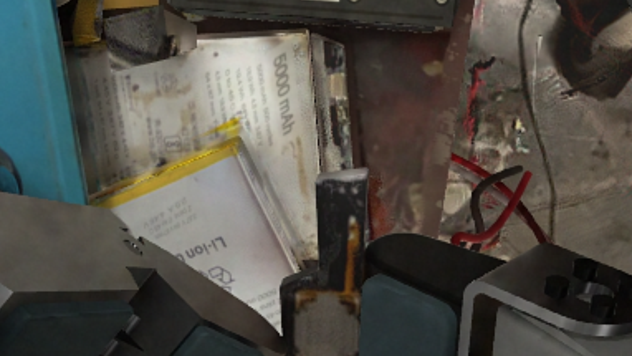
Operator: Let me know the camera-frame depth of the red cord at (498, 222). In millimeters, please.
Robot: 467 millimeters
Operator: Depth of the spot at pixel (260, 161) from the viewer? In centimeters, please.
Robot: 31.5 centimeters
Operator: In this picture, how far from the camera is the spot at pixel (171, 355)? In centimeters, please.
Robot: 19.7 centimeters
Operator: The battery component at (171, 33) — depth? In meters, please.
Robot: 0.303 meters
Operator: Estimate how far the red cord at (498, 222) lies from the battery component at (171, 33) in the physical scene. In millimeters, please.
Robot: 202 millimeters
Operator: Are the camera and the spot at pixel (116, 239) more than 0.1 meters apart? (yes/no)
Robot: yes
